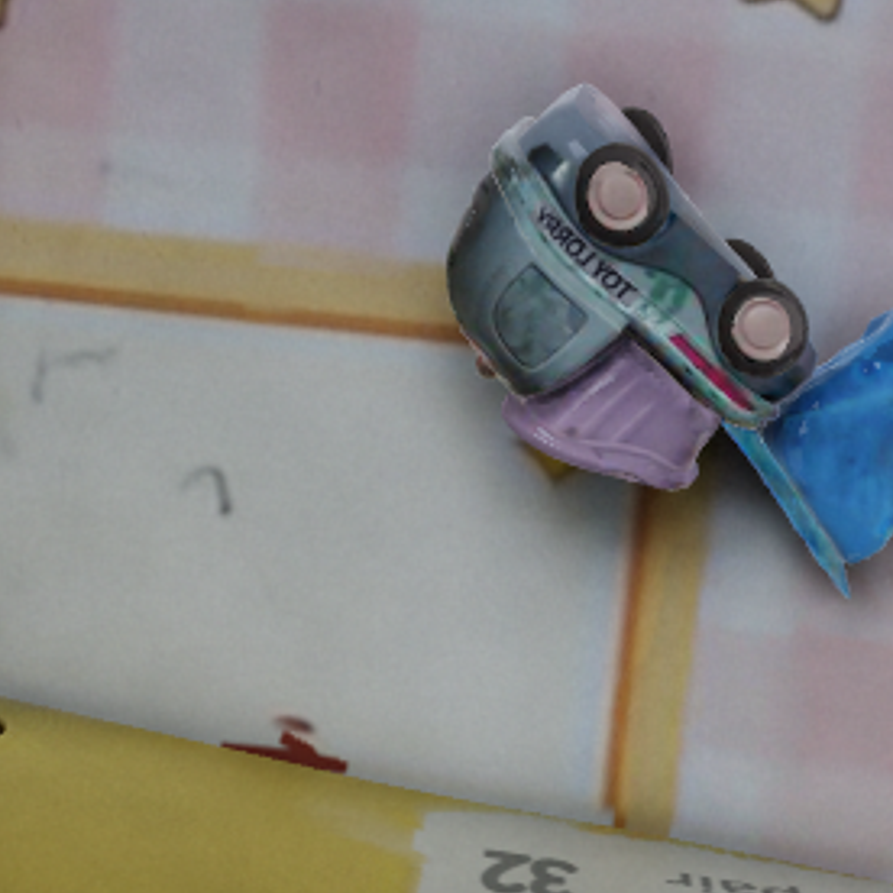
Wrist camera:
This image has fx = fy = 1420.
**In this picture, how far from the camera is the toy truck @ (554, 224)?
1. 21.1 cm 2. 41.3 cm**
1

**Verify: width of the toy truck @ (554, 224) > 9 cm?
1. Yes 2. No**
2

